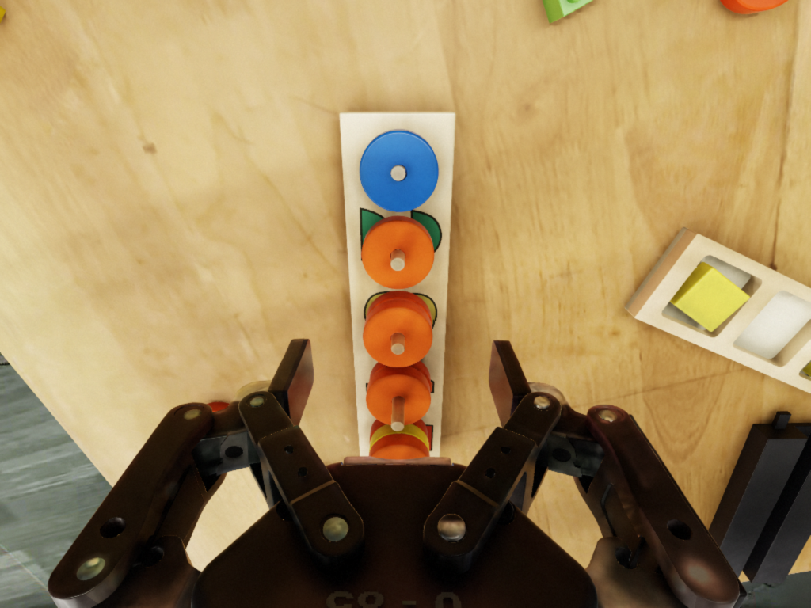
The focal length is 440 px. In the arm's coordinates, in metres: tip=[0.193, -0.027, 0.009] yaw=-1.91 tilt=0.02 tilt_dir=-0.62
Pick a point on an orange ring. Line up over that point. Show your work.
Orange ring: pixel (382, 233)
Going straight down, the gripper lands at: (400, 312)
Error right in the image ~ -0.008 m
Error up in the image ~ 0.038 m
Image right, in the arm's axes = (cos(yaw), sin(yaw)) = (cos(-1.91), sin(-1.91)) = (-0.333, -0.943)
Image up, in the arm's axes = (-sin(yaw), cos(yaw)) = (0.943, -0.333)
Move = error right * image right + error up * image up = -0.008 * (-0.333, -0.943) + 0.038 * (0.943, -0.333) = (0.038, -0.005) m
Goal = tip + move = (0.193, -0.027) + (0.038, -0.005) = (0.231, -0.032) m
Distance to move = sqrt(0.038**2 + (-0.005)**2) = 0.038 m
Lined up already (within 0.02 m)? 0.038 >= 0.02, so no
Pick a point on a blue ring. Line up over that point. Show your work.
Blue ring: pixel (414, 161)
Going straight down, the gripper lands at: (400, 312)
Error right in the image ~ 0.007 m
Error up in the image ~ 0.071 m
Image right, in the arm's axes = (cos(yaw), sin(yaw)) = (cos(-1.91), sin(-1.91)) = (-0.333, -0.943)
Image up, in the arm's axes = (-sin(yaw), cos(yaw)) = (0.943, -0.333)
Move = error right * image right + error up * image up = 0.007 * (-0.333, -0.943) + 0.071 * (0.943, -0.333) = (0.065, -0.030) m
Goal = tip + move = (0.193, -0.027) + (0.065, -0.030) = (0.258, -0.057) m
Distance to move = sqrt(0.065**2 + (-0.030)**2) = 0.072 m
Lined up already (within 0.02 m)? 0.072 >= 0.02, so no
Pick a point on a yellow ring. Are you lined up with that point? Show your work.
Yellow ring: pixel (409, 428)
Going straight down, the gripper lands at: (400, 312)
Error right in the image ~ 0.005 m
Error up in the image ~ -0.080 m
Image right, in the arm's axes = (cos(yaw), sin(yaw)) = (cos(-1.91), sin(-1.91)) = (-0.333, -0.943)
Image up, in the arm's axes = (-sin(yaw), cos(yaw)) = (0.943, -0.333)
Move = error right * image right + error up * image up = 0.005 * (-0.333, -0.943) + (-0.080) * (0.943, -0.333) = (-0.077, 0.022) m
Goal = tip + move = (0.193, -0.027) + (-0.077, 0.022) = (0.116, -0.005) m
Distance to move = sqrt((-0.077)**2 + 0.022**2) = 0.080 m
Lined up (within 0.02 m)? 0.080 >= 0.02, so no
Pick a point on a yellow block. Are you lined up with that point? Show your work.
Yellow block: pixel (716, 293)
Going straight down, the gripper lands at: (400, 312)
Error right in the image ~ 0.171 m
Error up in the image ~ 0.003 m
Image right, in the arm's axes = (cos(yaw), sin(yaw)) = (cos(-1.91), sin(-1.91)) = (-0.333, -0.943)
Image up, in the arm's axes = (-sin(yaw), cos(yaw)) = (0.943, -0.333)
Move = error right * image right + error up * image up = 0.171 * (-0.333, -0.943) + 0.003 * (0.943, -0.333) = (-0.054, -0.162) m
Goal = tip + move = (0.193, -0.027) + (-0.054, -0.162) = (0.139, -0.189) m
Distance to move = sqrt((-0.054)**2 + (-0.162)**2) = 0.171 m
Lined up (within 0.02 m)? 0.171 >= 0.02, so no
